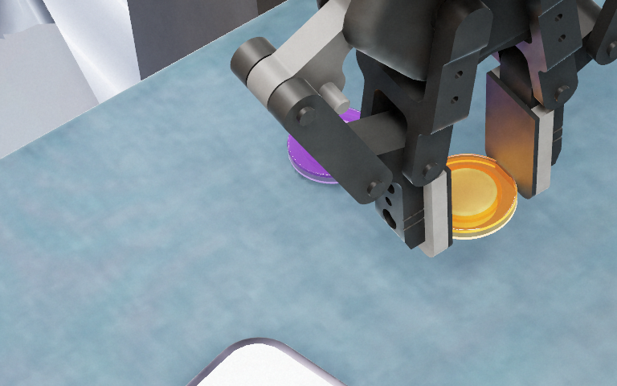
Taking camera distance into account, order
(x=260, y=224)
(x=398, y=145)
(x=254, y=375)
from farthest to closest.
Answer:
(x=260, y=224), (x=254, y=375), (x=398, y=145)

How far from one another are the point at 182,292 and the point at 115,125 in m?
0.07

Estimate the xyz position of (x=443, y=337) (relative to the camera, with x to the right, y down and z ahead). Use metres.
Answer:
(0.040, 0.043, 0.698)

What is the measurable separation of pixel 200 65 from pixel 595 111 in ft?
0.43

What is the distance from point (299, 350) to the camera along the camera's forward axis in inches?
27.48

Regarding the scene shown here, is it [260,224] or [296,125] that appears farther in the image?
[260,224]

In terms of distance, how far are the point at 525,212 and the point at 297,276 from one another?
0.241 feet

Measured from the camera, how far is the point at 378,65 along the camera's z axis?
0.62m

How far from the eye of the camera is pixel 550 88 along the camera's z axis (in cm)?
64.0

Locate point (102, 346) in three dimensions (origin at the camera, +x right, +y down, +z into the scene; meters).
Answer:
(-0.061, 0.046, 0.704)

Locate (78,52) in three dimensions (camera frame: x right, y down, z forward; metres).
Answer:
(-0.124, -0.076, 1.273)

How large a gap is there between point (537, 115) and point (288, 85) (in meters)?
0.10

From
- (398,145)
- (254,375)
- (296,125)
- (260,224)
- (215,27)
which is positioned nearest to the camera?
(296,125)

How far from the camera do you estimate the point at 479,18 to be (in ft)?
1.92

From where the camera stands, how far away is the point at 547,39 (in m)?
0.61

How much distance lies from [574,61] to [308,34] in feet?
0.30

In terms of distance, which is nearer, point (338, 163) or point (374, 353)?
point (338, 163)

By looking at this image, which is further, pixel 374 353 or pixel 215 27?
pixel 215 27

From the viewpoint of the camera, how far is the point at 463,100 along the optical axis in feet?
2.00

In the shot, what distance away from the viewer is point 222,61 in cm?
77.6

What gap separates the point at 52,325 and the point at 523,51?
0.17m

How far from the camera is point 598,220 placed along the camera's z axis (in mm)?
722

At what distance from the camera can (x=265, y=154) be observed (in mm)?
748
